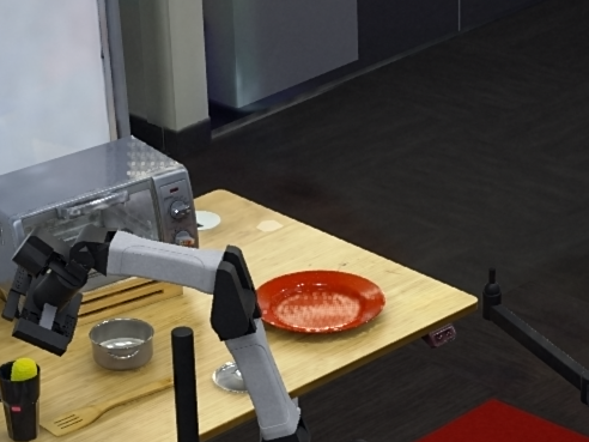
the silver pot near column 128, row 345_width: 0.4 feet
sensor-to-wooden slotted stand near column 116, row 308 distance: 15.0 feet
